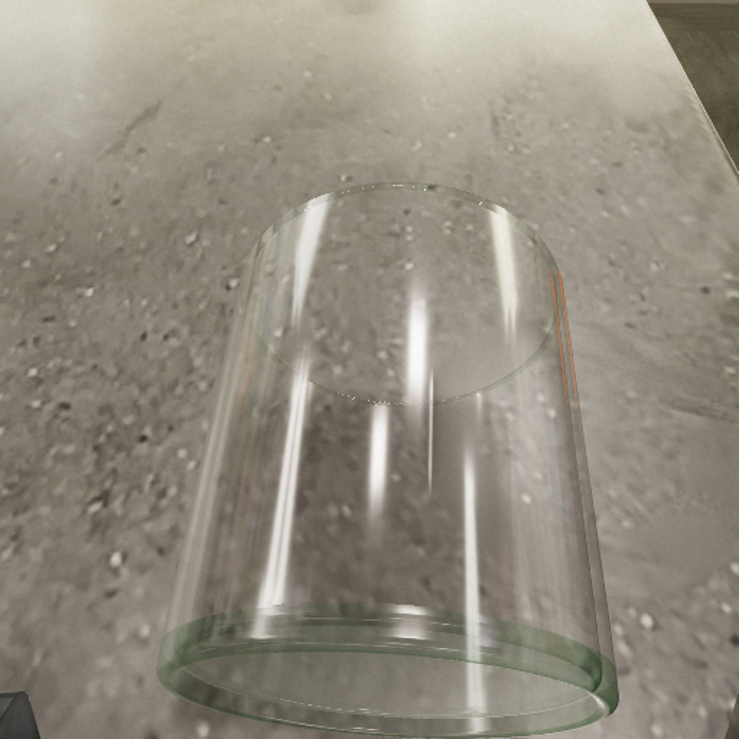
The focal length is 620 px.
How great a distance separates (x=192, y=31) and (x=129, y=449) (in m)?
0.300

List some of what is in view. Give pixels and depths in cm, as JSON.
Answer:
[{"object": "clear cup", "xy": [433, 427], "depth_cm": 9.2}]

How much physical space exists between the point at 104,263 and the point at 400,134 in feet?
0.481

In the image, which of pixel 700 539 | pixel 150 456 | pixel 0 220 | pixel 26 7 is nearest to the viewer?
pixel 700 539

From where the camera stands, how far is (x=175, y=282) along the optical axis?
0.752 ft

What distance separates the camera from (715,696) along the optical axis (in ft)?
0.450

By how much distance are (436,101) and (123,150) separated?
0.506 feet

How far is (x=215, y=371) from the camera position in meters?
0.201

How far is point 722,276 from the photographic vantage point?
22.4 cm

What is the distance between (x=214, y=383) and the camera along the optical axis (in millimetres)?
198

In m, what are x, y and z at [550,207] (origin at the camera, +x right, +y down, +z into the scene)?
(0.074, -0.067, 0.253)

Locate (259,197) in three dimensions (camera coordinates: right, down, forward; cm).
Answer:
(-4.7, -7.3, 26.2)

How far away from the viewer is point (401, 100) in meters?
0.312

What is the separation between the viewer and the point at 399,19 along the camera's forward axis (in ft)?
1.234

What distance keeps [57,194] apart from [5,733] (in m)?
0.249

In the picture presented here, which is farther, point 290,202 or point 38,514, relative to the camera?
point 290,202

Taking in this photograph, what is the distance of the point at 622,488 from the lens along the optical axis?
17.0 cm

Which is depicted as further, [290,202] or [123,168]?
[123,168]
